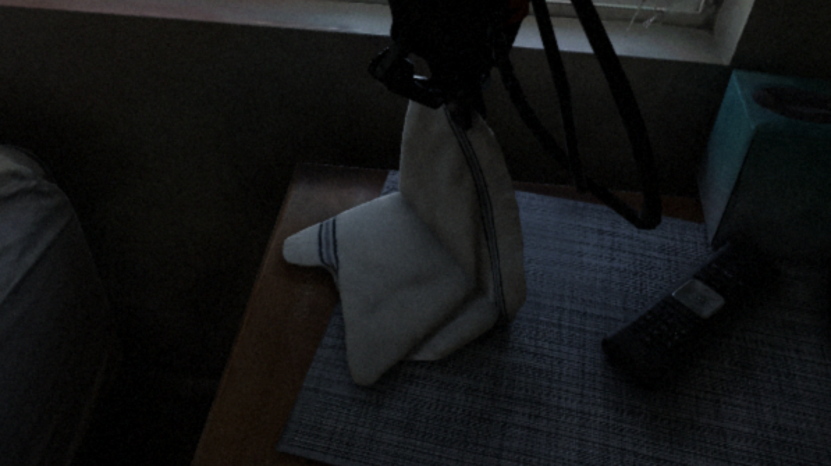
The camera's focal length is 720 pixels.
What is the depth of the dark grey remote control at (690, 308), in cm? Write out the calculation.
Real size ≈ 4.7 cm
Opposite edges: (672, 287), (711, 332)
Size in the image = √((711 - 672)² + (332 - 287)²) = 60 px
Depth = focal length · real size / size in the image = 720 · 4.7 / 60 = 56.4 cm
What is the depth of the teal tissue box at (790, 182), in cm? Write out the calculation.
Real size ≈ 16.9 cm
Opposite edges: (779, 255), (807, 77)
Size in the image = √((807 - 779)² + (255 - 77)²) = 180 px
Depth = focal length · real size / size in the image = 720 · 16.9 / 180 = 67.6 cm
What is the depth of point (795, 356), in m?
0.590
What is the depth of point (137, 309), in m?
1.111
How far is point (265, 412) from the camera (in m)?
0.539
